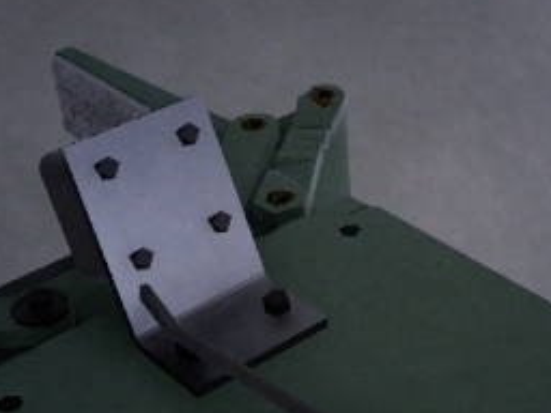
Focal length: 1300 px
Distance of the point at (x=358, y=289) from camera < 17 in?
yes
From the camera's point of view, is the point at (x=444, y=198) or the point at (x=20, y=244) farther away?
the point at (x=444, y=198)
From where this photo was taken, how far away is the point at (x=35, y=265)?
40.1 in
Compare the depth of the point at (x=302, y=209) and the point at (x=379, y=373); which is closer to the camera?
the point at (x=379, y=373)
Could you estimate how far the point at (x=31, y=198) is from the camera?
41.0 in
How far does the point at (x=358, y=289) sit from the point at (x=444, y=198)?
38.0 in
